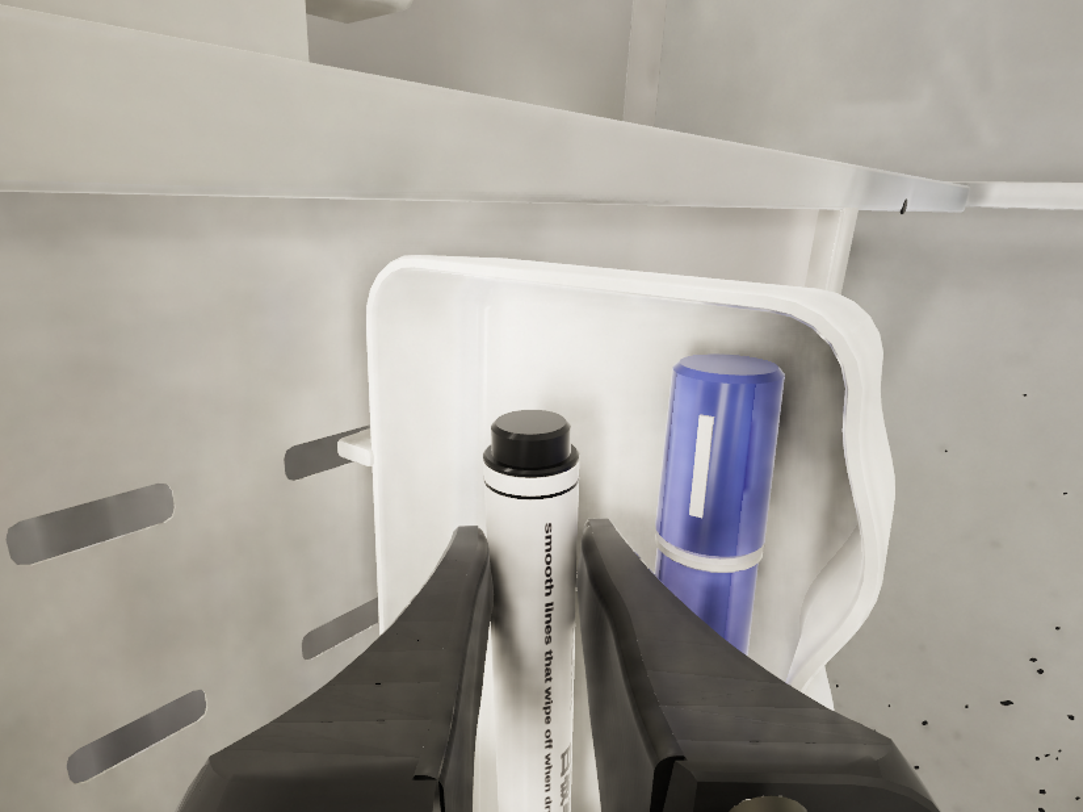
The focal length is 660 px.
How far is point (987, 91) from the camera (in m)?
0.53
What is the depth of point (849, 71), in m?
0.59
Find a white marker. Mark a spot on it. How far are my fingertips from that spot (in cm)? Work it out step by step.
Where the fingertips would meet: pixel (533, 563), depth: about 12.4 cm
White marker: pixel (513, 477), depth: about 10.7 cm
Forward = object depth - fingertip depth = 10.7 - 12.4 = -1.7 cm
Right of the fingertips: about -0.4 cm
Down from the fingertips: about -1.7 cm
Straight-line distance = sqrt(forward^2 + right^2 + down^2) = sqrt((-1.7)^2 + (-0.4)^2 + (-1.7)^2) = 2.4 cm
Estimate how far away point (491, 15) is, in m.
0.52
